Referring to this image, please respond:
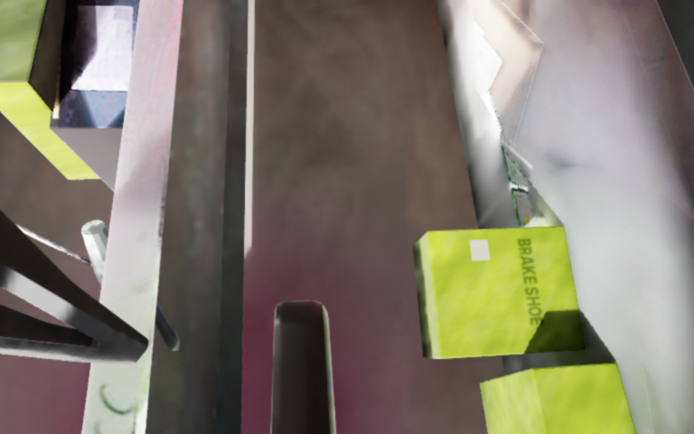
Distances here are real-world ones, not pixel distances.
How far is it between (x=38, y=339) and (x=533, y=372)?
361mm

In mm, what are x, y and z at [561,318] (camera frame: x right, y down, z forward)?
(203, 96, 460)

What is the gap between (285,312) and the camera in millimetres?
94

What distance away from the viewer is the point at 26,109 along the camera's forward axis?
1.148 feet

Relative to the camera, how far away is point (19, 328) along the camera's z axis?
16.3cm

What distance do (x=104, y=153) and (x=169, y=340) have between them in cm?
16.2

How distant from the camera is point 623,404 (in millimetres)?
395

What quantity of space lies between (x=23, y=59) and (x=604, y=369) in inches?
19.70

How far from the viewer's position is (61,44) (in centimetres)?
37.1

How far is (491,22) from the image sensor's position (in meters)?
0.630

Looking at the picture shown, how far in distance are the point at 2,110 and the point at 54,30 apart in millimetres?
71

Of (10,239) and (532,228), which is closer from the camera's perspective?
(10,239)

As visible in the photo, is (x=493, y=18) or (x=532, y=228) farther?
(x=493, y=18)

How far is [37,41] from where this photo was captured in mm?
338

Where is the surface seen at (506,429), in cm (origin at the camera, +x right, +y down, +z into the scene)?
(15.0, 20.0, 45.7)

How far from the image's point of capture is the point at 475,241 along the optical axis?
473mm

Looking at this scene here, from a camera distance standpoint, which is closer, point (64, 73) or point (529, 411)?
point (64, 73)

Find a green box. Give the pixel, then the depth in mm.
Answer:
[496,307], 458 mm
